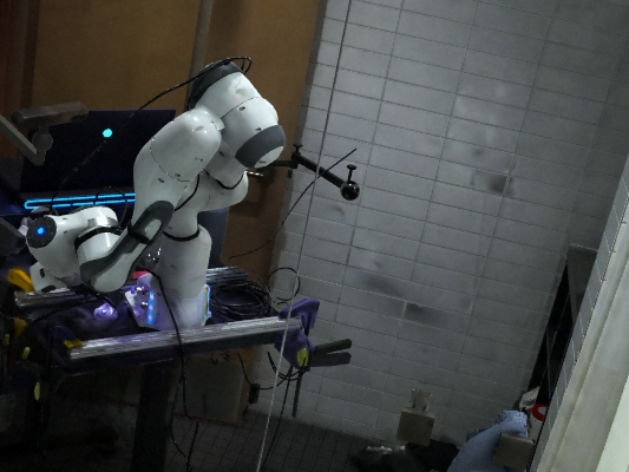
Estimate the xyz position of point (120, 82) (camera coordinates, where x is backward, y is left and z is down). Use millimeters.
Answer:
(-3211, 604, -481)

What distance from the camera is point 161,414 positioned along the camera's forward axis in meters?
2.429

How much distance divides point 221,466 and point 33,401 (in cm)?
69.2

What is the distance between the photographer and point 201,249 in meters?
2.255

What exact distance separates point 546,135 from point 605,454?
56.46 inches

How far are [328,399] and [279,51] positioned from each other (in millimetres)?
1317

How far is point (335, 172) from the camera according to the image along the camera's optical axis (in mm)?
3443

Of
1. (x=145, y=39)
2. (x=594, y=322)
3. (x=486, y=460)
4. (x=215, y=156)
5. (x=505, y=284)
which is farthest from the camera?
(x=505, y=284)

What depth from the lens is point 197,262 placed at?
2265 millimetres

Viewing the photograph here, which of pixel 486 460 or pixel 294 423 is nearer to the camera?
pixel 486 460

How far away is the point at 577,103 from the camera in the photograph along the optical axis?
322.6cm

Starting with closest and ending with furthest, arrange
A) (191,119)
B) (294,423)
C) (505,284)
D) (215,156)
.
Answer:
(191,119)
(215,156)
(505,284)
(294,423)

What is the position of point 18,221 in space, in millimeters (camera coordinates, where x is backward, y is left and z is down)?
(-2584, 743, -37)

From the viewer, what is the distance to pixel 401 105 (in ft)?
10.912

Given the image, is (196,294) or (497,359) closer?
(196,294)

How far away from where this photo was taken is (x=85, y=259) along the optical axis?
2.015 meters

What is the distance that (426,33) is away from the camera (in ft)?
10.600

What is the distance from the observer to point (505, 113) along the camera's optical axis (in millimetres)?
3277

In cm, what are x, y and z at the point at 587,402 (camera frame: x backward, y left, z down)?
(-211.5, -56.1, 34.4)

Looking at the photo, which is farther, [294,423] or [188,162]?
[294,423]

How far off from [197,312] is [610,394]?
91.0 cm

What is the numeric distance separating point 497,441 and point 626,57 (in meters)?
1.919

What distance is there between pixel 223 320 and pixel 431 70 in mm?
1245
